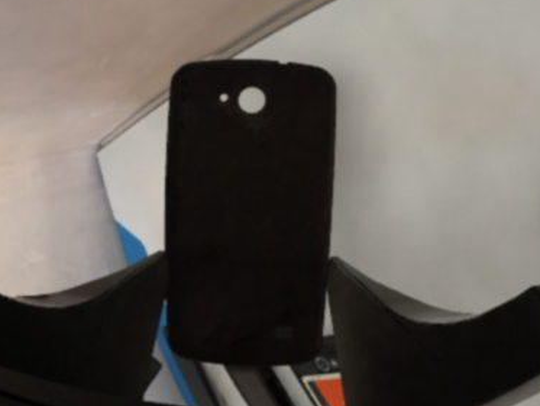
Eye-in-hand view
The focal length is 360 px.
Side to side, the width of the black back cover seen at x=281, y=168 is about 7.0 cm.
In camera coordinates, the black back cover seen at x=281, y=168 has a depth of 14.9 cm.
